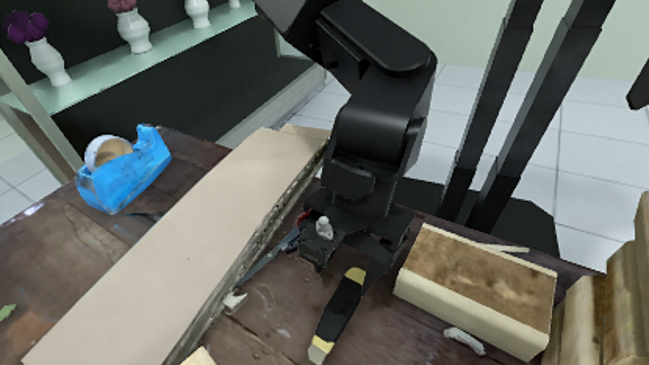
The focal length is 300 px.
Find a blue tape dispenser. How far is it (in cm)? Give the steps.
Position in the image: (99, 188)
Edges: (86, 201), (162, 140)
Size in pixels = √((162 - 86)² + (201 - 140)²) = 97 px
Physical size ≈ 19.1 cm
Depth = focal length × physical size / size in pixels = 300 × 19.1 / 97 = 59.1 cm
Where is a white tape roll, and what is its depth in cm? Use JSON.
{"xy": [107, 144], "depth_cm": 58.1}
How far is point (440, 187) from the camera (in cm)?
121.2
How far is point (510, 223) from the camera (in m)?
1.047
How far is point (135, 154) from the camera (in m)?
0.599
